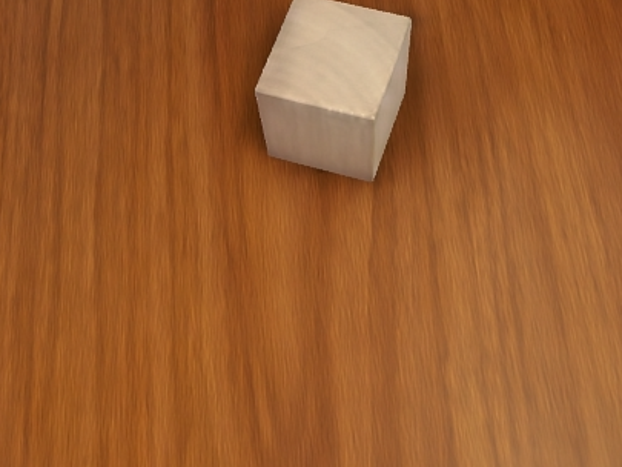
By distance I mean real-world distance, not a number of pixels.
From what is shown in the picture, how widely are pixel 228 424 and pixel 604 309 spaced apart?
91 mm

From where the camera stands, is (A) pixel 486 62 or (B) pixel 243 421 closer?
(B) pixel 243 421

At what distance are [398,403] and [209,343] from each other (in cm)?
4.7

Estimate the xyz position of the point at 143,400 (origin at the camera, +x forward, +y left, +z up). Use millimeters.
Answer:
(180, 40, -39)

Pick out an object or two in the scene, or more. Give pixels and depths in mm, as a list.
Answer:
- wooden cube [349, 100]: 175 mm

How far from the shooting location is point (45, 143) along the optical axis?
211mm

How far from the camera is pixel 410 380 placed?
0.180 metres

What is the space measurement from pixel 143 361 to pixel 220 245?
35 mm

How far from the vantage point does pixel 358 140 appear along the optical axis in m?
0.183

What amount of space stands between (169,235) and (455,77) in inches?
3.39

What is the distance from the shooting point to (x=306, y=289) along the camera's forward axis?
0.190 metres

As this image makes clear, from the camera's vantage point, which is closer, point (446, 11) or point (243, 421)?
point (243, 421)

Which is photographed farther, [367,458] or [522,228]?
[522,228]

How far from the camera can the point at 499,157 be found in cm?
20.2

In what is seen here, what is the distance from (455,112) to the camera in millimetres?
208

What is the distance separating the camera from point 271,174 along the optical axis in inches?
8.00

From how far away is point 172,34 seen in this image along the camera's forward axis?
0.732 feet

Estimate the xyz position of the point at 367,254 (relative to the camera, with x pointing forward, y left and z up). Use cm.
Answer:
(19.3, -1.4, -0.5)
